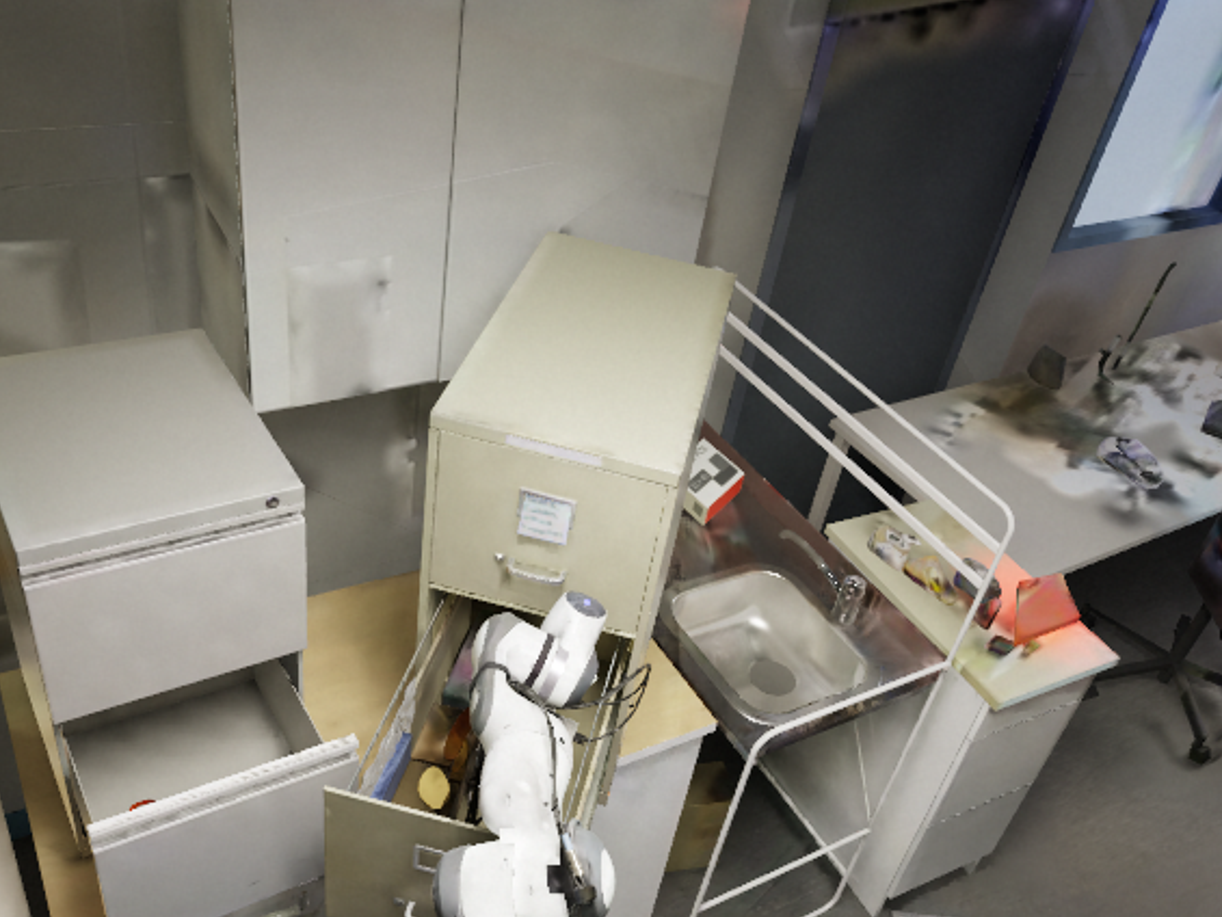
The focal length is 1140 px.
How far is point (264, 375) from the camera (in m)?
2.089
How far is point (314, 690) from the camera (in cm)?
222.6
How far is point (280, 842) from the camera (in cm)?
174.8
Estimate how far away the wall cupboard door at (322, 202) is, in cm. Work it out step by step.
True span ≈ 38.0 cm
Opposite edges: (238, 202), (449, 202)
Apparent span = 449 - 238 = 211 px
Depth = focal length * true span / apparent span = 1140 * 38.0 / 211 = 205.3 cm
